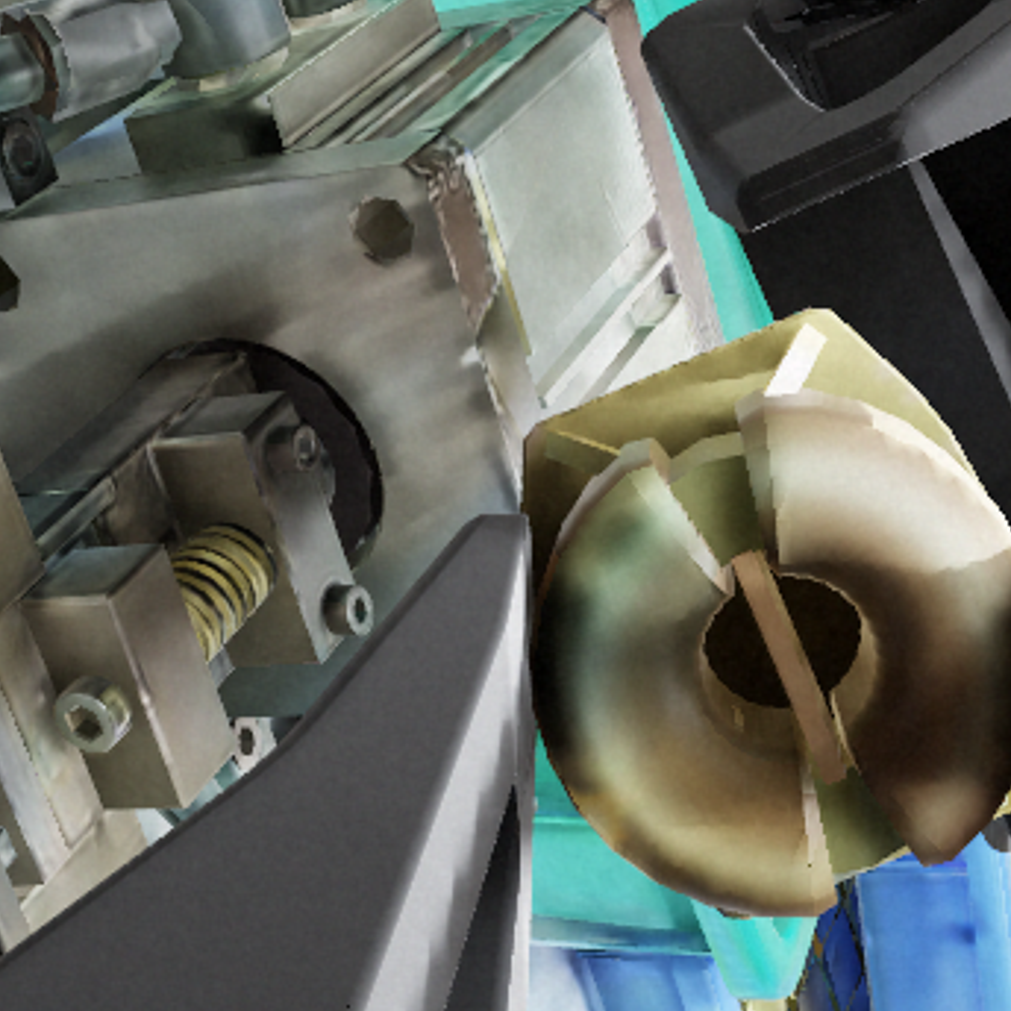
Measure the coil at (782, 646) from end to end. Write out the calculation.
Actual size ≈ 3.0 cm
Edges: (665, 367), (874, 866)
Size in the image = √((874 − 665)² + (866 − 367)²) = 541 px
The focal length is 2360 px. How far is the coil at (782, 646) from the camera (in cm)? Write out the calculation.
Distance = focal length × actual size / size in the image = 2360 × 3.0 / 541 = 13.1 cm
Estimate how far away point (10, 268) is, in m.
0.390
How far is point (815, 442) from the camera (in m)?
0.118
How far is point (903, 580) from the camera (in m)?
0.118
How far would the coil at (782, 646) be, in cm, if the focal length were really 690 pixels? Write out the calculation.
Distance = focal length × actual size / size in the image = 690 × 3.0 / 541 = 3.8 cm
